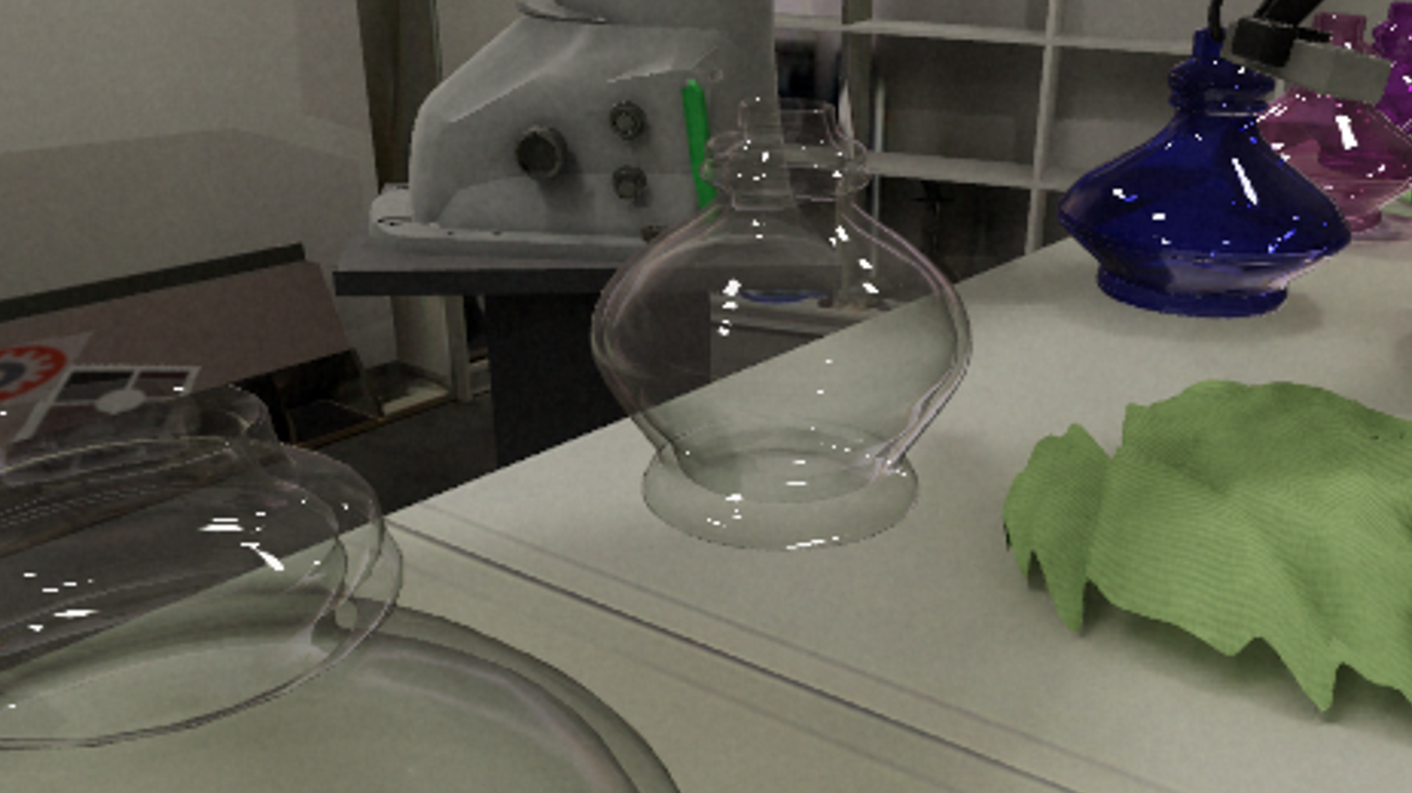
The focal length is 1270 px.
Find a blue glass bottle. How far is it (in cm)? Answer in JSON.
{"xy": [1184, 248], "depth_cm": 59.2}
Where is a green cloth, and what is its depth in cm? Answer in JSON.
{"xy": [1254, 553], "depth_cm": 33.3}
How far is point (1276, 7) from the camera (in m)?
0.411
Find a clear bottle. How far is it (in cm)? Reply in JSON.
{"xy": [806, 407], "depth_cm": 34.8}
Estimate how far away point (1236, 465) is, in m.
0.370
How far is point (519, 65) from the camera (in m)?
0.607
